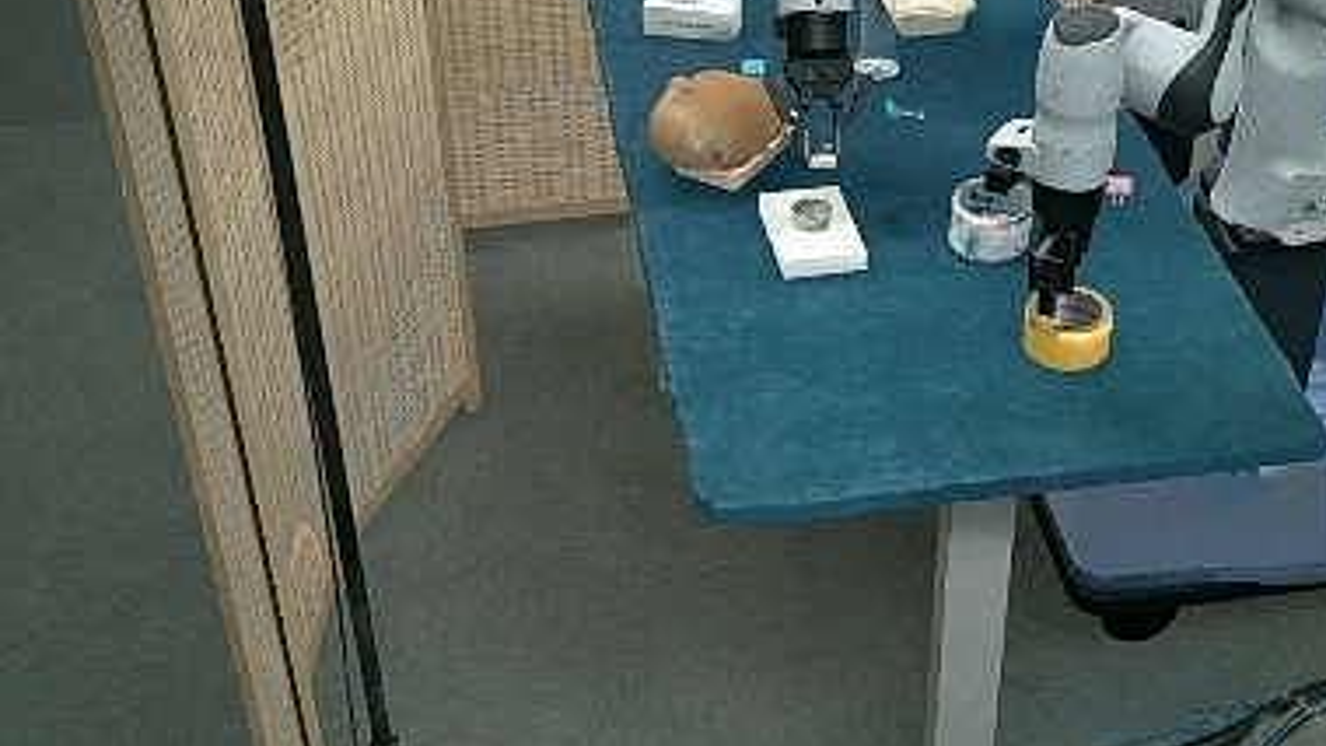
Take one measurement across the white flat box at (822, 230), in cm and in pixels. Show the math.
Physical size ≈ 10.2 cm
Edges: (770, 236), (852, 227)
Size in the image = √((852 − 770)² + (236 − 227)²) = 82 px
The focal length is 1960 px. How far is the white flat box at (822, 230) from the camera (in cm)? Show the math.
Distance from the camera = focal length × physical size / size in the image = 1960 × 10.2 / 82 = 243.8 cm
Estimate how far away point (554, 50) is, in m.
3.506
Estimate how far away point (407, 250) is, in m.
2.966
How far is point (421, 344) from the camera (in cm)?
307.6
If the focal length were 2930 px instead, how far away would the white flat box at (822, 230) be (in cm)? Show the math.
Distance from the camera = focal length × physical size / size in the image = 2930 × 10.2 / 82 = 364.5 cm
